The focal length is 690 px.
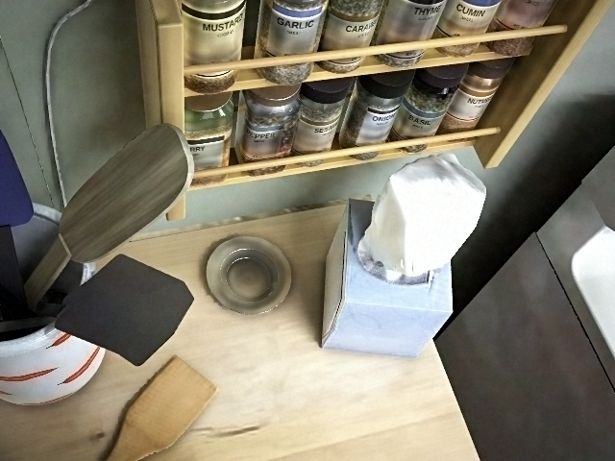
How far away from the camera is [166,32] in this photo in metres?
0.402

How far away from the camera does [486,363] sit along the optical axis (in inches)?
44.05

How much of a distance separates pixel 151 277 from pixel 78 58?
180mm

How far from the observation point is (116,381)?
2.337 ft

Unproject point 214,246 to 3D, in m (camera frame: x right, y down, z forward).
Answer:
(-0.108, 0.019, 0.806)

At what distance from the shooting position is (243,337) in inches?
29.80

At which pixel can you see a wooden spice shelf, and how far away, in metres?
(571, 33), 0.520 metres

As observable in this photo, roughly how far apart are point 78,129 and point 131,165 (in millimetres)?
139

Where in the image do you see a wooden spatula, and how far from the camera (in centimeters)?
[178, 385], 71.6 centimeters

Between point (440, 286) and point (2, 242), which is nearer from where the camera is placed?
point (2, 242)

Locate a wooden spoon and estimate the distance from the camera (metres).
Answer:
(106, 199), 0.534 metres

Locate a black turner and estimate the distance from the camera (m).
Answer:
(96, 311), 0.540 m

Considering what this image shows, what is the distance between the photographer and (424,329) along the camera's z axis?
0.701 m

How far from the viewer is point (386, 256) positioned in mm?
642

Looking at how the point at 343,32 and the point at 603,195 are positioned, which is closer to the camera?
the point at 343,32

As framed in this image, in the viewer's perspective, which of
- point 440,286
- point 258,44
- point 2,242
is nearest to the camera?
point 258,44

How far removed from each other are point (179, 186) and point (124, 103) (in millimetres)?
173

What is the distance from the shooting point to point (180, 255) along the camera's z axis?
0.793m

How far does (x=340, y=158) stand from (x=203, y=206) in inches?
8.45

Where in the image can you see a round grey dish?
(253, 279)

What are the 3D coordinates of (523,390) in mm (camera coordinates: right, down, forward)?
(321, 238, 1027)

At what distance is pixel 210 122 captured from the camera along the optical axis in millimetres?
524
